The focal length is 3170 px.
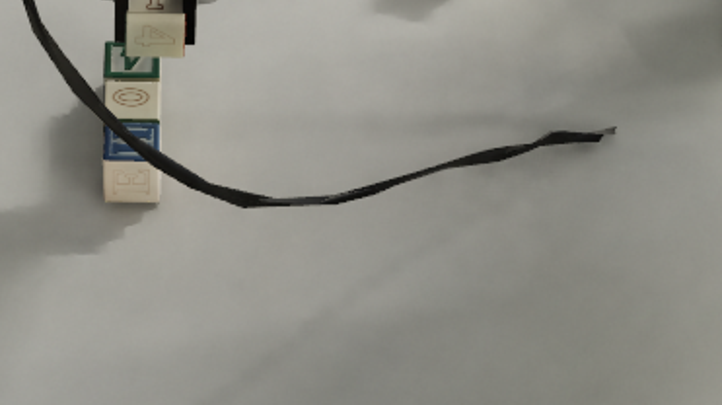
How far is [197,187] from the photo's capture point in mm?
1533

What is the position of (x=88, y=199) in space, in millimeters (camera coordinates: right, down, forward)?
(-143, -2, 1676)

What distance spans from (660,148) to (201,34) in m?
0.265

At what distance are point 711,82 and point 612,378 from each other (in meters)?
0.239

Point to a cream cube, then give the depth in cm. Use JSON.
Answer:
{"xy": [131, 98], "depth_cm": 168.9}

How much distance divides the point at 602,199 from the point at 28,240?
30.5 cm

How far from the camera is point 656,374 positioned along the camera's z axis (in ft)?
5.259

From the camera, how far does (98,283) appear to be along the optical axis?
64.23 inches

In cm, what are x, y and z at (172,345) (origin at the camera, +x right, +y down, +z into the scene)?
(-9.5, 7.2, 160.2)

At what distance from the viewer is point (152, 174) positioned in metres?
1.660

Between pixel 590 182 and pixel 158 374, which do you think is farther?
pixel 590 182

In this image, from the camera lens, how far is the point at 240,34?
1.778 meters

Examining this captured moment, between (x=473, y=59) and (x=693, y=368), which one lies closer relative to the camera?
(x=693, y=368)

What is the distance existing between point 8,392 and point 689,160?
1.309ft

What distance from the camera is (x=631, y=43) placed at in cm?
178.8

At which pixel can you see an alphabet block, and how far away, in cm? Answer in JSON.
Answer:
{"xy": [148, 12], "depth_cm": 164.3}

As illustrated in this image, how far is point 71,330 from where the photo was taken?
160.7cm

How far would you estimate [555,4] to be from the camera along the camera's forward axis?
71.24 inches
